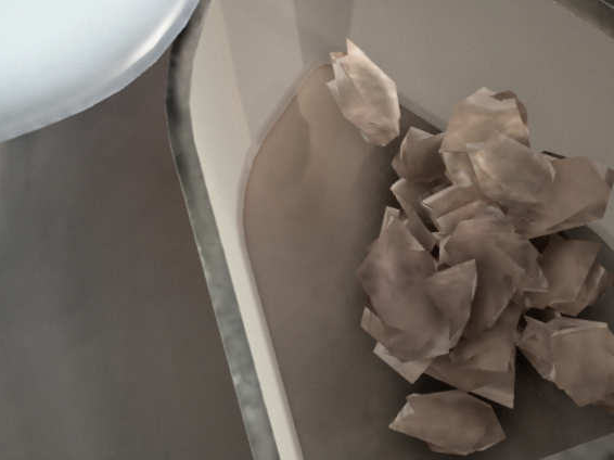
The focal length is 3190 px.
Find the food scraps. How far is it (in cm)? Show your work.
Pixel: (442, 281)
Edge pixels: (484, 86), (484, 448)
Size in the image = 448 - 86 = 362 px
Real size ≈ 6.9 cm
Distance from the camera = focal length × real size / size in the image = 3190 × 6.9 / 362 = 60.8 cm
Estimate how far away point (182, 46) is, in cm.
56.9
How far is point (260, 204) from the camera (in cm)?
63.6
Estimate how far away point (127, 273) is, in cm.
63.2
